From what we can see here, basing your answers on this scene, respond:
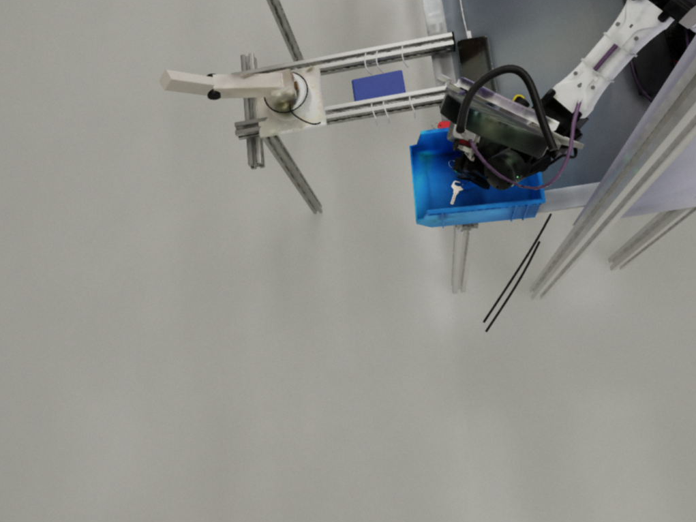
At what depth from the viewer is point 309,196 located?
1932 millimetres

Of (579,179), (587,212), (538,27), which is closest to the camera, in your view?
(587,212)

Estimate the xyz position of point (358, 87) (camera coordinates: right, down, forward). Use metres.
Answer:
(0.023, -0.372, 1.327)

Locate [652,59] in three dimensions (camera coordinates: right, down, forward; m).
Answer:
(0.603, -0.399, 1.236)

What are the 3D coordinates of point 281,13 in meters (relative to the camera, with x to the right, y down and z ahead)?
(-0.200, -0.748, 1.864)

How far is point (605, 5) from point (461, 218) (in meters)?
0.56

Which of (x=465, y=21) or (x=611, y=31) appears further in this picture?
(x=465, y=21)

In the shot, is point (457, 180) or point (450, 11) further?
point (450, 11)

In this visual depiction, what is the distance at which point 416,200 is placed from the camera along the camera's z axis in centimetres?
123.0

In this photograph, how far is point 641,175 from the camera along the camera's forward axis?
34.46 inches

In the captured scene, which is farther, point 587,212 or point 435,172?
point 435,172

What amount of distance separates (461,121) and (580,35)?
2.329ft

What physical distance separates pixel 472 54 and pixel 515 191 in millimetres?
314

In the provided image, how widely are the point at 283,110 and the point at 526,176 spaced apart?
530mm

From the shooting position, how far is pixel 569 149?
0.91 m

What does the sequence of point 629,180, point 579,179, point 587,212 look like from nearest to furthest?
point 629,180 → point 587,212 → point 579,179

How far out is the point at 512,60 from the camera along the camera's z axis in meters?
1.30

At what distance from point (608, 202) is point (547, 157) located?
4.76 inches

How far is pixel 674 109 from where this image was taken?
73.6cm

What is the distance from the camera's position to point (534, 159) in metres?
1.01

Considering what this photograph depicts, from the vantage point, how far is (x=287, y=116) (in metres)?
1.30

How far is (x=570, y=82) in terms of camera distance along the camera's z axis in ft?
3.10

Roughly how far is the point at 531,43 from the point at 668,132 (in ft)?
2.11
